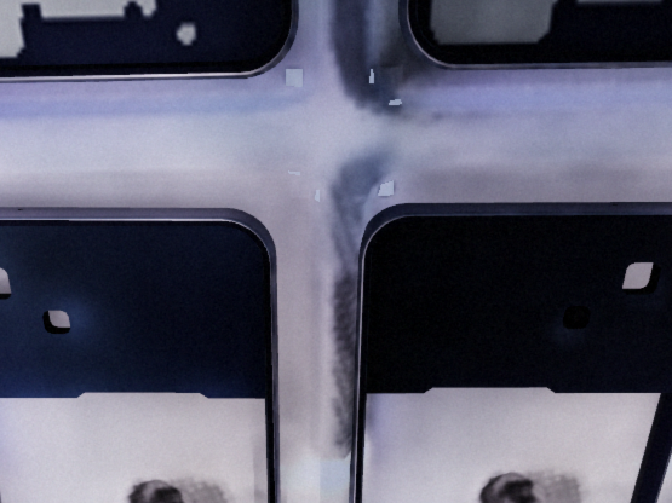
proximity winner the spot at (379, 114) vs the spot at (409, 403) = spot at (379, 114)
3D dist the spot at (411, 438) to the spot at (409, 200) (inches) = 2.4
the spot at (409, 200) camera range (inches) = 4.9
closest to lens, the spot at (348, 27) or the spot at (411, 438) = spot at (348, 27)
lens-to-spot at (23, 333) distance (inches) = 4.9
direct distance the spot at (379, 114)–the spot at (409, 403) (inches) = 2.8
